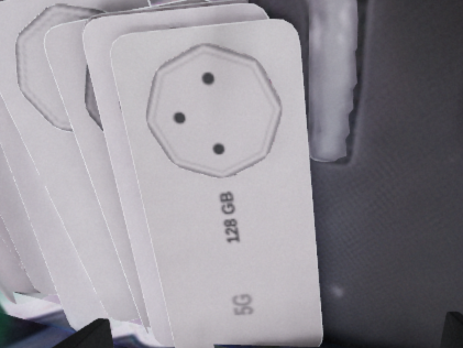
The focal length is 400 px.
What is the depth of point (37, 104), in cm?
17.7
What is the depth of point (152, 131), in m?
0.169
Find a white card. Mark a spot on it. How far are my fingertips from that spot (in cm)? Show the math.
Where the fingertips would meet: at (277, 332), depth ≈ 10.9 cm
White card: at (217, 82), depth ≈ 16.2 cm
Forward = object depth − fingertip depth = 16.2 − 10.9 = 5.3 cm
Right of the fingertips ≈ -2.5 cm
Down from the fingertips ≈ -7.8 cm
Straight-line distance = √(forward² + right² + down²) = √(5.3² + (-2.5)² + (-7.8)²) = 9.8 cm
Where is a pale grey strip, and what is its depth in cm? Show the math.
Position in the image: (339, 60)
Edges: (309, 69), (356, 70)
Span in the image = √((356 − 309)² + (70 − 69)²) = 47 px
True span ≈ 1.9 cm
Depth = focal length × true span / span in the image = 400 × 1.9 / 47 = 16.2 cm
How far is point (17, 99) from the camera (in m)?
0.177
